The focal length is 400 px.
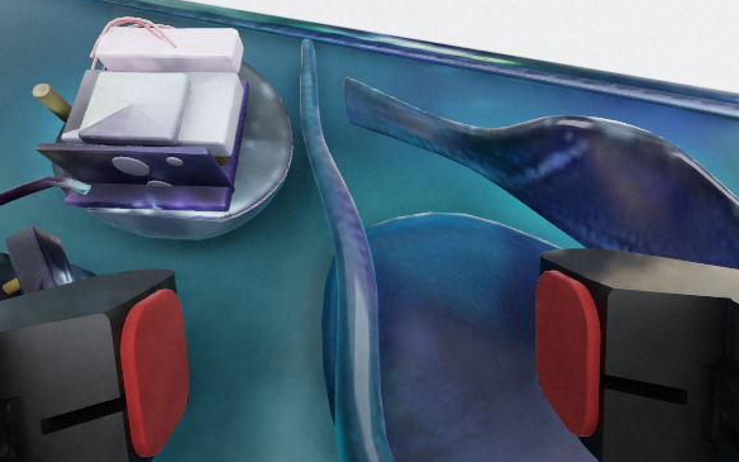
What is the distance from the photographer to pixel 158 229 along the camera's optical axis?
159mm

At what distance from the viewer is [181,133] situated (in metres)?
0.136

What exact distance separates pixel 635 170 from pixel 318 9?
18.8 centimetres

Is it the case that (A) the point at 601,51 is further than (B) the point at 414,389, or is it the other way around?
(A) the point at 601,51

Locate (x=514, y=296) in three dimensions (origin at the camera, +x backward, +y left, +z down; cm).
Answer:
(-14.9, -5.4, 2.5)

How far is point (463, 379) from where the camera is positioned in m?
0.137

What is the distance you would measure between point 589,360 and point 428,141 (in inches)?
3.70

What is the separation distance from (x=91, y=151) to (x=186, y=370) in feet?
0.257

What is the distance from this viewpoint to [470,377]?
0.137 metres

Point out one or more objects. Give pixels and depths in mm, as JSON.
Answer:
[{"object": "grey cover", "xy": [191, 166], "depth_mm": 133}]

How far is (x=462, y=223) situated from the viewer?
0.167 metres

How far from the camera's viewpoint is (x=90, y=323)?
0.072 meters

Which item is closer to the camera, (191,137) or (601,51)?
(191,137)

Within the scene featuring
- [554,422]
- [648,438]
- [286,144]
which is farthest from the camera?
[286,144]

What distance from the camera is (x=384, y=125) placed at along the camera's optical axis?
164 mm

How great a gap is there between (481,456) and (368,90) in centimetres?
14.5

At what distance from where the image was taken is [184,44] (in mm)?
142

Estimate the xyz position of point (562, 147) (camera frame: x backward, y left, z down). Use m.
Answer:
(-0.120, -0.057, -0.025)
